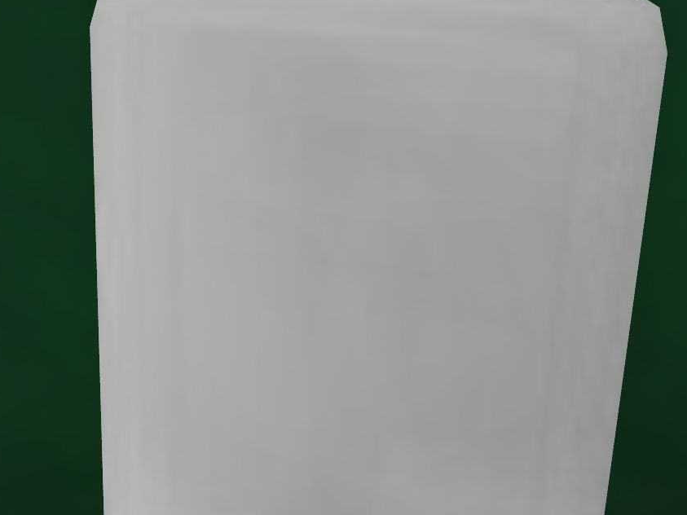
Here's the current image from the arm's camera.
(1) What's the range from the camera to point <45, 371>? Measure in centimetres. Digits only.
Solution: 14.5
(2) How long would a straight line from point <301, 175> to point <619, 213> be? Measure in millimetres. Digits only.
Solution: 22
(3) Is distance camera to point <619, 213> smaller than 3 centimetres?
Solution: no
